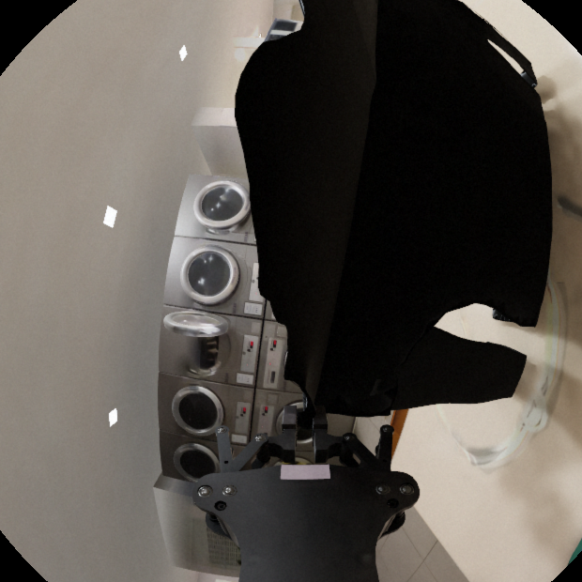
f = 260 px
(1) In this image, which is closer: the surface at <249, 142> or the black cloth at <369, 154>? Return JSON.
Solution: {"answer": "surface at <249, 142>"}
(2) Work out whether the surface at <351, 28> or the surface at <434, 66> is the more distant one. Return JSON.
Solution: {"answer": "surface at <434, 66>"}
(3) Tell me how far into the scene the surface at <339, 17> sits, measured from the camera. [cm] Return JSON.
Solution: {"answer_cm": 7.2}
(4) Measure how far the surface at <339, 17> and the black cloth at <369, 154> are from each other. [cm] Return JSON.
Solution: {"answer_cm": 10.7}
